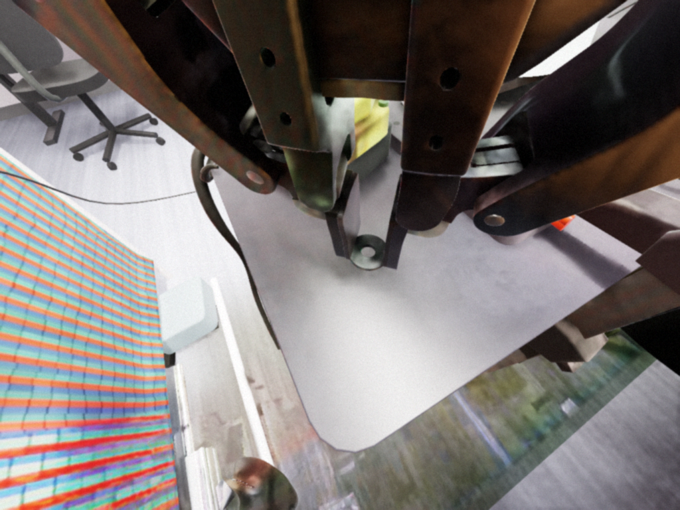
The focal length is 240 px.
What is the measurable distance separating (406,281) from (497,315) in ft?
0.16

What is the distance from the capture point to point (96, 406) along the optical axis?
1.750ft

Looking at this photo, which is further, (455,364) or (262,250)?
(262,250)

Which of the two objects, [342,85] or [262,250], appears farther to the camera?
[262,250]

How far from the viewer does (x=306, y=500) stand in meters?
0.70

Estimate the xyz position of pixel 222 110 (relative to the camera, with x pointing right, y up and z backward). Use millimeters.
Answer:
(-29, 36, -59)

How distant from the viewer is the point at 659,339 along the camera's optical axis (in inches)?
31.63

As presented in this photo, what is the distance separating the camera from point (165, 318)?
90.0 centimetres

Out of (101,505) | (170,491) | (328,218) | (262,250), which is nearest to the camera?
(328,218)

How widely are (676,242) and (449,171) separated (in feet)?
0.45

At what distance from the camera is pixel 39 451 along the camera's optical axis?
1.342 feet

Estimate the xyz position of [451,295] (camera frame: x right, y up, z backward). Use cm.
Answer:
(6.3, -2.3, -13.5)

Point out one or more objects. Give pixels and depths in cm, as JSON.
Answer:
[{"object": "washer", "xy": [360, 241], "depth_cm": 11.4}]

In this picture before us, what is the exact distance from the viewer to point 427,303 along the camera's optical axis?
0.13 metres

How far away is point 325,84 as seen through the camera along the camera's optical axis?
4.1 centimetres

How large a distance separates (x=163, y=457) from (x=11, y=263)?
0.58 meters

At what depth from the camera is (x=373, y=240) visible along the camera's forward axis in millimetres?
114

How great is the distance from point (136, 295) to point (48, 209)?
339 millimetres
